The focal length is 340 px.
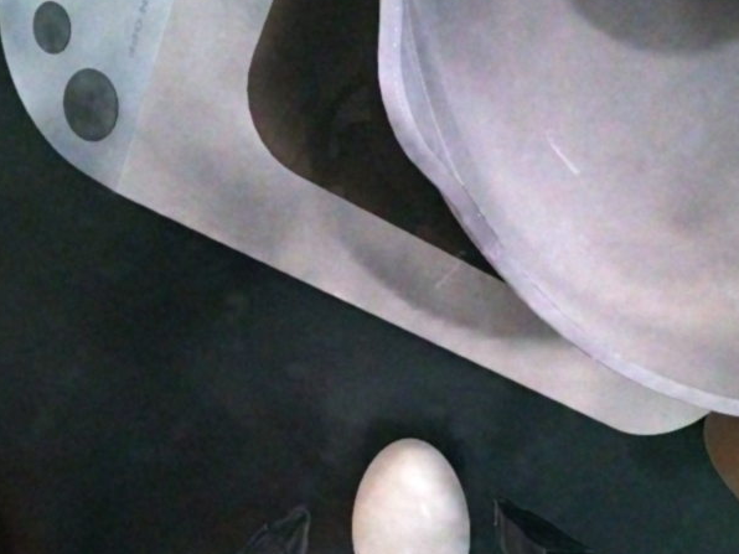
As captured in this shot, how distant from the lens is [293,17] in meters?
0.059

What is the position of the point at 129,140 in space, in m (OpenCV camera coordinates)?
(-0.046, -0.026, 0.064)

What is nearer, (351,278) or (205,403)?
(351,278)

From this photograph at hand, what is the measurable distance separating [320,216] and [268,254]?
0.54 inches

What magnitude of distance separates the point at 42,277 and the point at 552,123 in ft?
0.473

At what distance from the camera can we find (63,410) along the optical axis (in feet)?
0.389

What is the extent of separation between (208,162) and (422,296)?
0.166 feet

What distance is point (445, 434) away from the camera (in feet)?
0.403

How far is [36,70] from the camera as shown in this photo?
0.067 meters

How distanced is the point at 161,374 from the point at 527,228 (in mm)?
121

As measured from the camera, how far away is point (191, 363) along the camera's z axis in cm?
11.4

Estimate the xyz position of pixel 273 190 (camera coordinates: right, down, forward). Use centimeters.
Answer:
(-1.9, -1.7, 6.7)

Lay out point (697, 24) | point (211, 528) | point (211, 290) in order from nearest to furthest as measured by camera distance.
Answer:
point (697, 24) < point (211, 290) < point (211, 528)

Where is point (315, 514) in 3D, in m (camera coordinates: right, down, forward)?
(-0.022, 0.094, 0.133)

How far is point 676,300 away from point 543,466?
9.5cm

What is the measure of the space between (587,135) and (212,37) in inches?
2.71

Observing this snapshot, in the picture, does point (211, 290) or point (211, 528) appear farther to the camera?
point (211, 528)

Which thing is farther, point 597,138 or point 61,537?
point 61,537

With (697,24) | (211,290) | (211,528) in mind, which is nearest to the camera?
(697,24)

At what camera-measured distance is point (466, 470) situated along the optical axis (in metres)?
0.127

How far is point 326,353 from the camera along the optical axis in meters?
0.113

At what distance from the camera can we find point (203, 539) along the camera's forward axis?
13.6cm

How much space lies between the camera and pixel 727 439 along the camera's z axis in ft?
0.334
